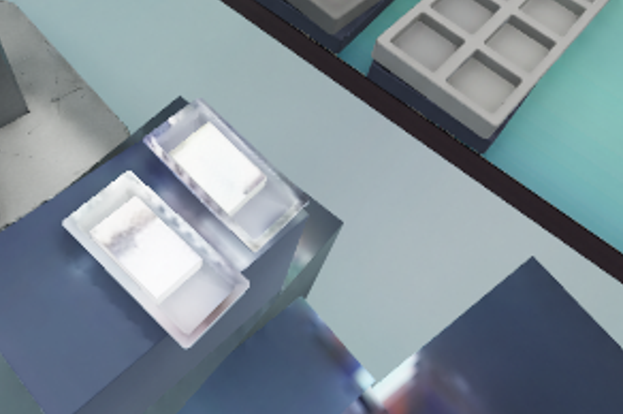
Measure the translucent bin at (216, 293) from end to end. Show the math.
Actual size ≈ 18.1 cm
Edge pixels: (96, 195), (218, 317)
Size in the image = √((218 - 96)² + (317 - 195)²) = 173 px
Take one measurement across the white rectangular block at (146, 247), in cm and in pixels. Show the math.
Actual size ≈ 10.3 cm
Edge pixels: (113, 213), (181, 284)
Size in the image = √((181 - 113)² + (284 - 213)²) = 98 px
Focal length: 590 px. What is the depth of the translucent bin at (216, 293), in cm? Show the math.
Distance from the camera = focal length × actual size / size in the image = 590 × 18.1 / 173 = 61.7 cm
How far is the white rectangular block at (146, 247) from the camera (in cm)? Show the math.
Distance from the camera = focal length × actual size / size in the image = 590 × 10.3 / 98 = 62.0 cm
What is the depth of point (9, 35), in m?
1.252
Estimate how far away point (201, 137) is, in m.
0.672
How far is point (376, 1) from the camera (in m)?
0.665
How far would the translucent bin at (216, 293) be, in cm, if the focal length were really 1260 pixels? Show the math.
Distance from the camera = focal length × actual size / size in the image = 1260 × 18.1 / 173 = 131.8 cm
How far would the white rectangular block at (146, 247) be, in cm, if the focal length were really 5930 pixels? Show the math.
Distance from the camera = focal length × actual size / size in the image = 5930 × 10.3 / 98 = 623.3 cm
